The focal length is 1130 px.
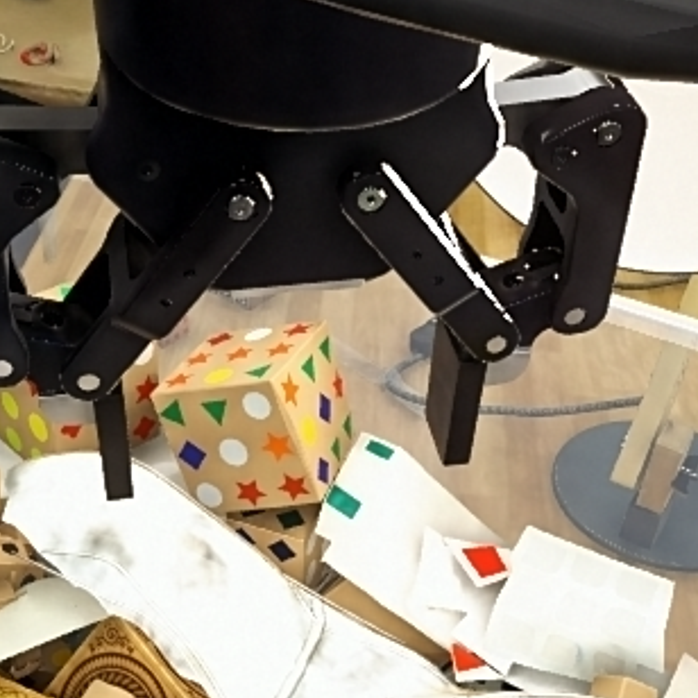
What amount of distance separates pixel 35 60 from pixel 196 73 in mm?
1151

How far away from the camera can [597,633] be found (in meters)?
0.443

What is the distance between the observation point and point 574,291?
0.260 meters

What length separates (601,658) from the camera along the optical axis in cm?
44.4

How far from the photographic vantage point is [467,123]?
22.8 centimetres

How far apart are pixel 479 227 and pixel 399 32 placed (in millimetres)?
890

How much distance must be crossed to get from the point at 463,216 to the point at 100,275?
84.6 cm

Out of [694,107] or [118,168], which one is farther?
[694,107]

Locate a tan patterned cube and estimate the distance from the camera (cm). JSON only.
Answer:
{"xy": [250, 427], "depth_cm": 43.5}

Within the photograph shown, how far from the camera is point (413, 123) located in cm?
22.5

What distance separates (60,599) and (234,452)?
89 mm

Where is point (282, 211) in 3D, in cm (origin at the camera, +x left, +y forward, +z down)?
(1.4, 23.2, -2.7)

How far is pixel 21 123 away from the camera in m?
0.218

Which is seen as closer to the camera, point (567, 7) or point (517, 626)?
point (567, 7)

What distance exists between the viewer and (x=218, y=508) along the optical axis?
458mm

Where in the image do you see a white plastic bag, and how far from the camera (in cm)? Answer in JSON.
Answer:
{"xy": [223, 603], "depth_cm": 40.3}

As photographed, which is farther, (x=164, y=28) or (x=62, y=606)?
(x=62, y=606)

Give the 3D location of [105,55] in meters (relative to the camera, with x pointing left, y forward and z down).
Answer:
(0.044, 0.205, -0.052)

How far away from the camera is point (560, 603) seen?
450 millimetres
